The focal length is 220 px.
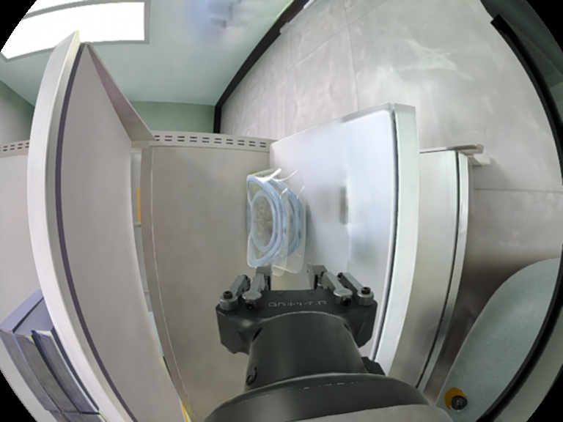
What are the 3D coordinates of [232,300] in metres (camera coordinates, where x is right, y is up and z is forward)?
(-0.026, -0.047, 0.110)

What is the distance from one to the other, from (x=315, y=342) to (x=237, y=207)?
41.3cm

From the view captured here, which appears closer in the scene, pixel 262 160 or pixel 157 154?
pixel 157 154

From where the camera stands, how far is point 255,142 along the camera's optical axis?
0.468 meters

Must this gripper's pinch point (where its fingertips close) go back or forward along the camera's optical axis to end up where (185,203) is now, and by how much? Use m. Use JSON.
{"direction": "forward", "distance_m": 0.178}

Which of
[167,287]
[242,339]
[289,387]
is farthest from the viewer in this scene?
[167,287]

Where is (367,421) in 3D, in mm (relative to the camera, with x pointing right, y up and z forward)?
(14, -35, 23)

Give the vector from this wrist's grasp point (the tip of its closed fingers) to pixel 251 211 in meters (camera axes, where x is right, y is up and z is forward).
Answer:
(-0.069, 0.056, 0.214)

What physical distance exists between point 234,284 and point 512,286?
1.582 feet

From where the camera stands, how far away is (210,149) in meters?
0.426

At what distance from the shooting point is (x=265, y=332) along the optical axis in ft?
0.267

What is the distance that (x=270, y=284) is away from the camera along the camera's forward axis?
170 mm

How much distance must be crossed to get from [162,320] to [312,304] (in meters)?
0.421

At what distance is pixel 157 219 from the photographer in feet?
1.256

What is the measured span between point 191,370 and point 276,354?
0.540m

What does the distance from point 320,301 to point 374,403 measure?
0.093 meters

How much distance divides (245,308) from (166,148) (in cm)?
38.0

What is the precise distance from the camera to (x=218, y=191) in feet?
1.443

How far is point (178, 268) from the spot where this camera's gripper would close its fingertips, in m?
0.285

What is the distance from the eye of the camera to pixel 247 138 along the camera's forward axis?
45.8 centimetres

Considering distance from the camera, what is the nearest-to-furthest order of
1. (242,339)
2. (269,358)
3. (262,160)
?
(269,358) < (242,339) < (262,160)

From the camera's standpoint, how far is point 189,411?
1.329 ft

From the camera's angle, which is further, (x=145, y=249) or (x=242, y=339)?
(x=145, y=249)

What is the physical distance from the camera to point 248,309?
0.362 ft

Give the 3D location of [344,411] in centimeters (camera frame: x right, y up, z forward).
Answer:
(1.2, -3.6, 2.8)

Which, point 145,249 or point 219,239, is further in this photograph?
point 219,239

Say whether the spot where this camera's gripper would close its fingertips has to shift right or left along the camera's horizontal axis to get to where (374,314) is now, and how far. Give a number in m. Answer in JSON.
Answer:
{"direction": "right", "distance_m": 0.045}
